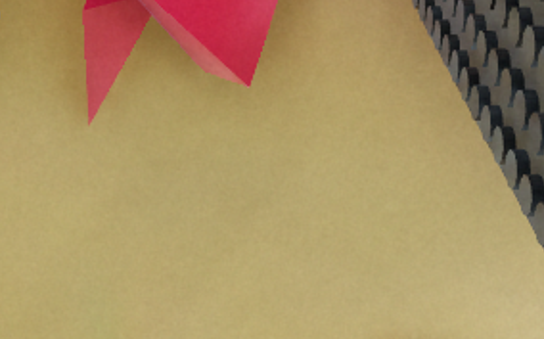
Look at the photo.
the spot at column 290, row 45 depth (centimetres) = 14.1
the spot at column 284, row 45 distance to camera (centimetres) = 14.1
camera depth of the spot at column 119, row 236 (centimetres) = 15.1
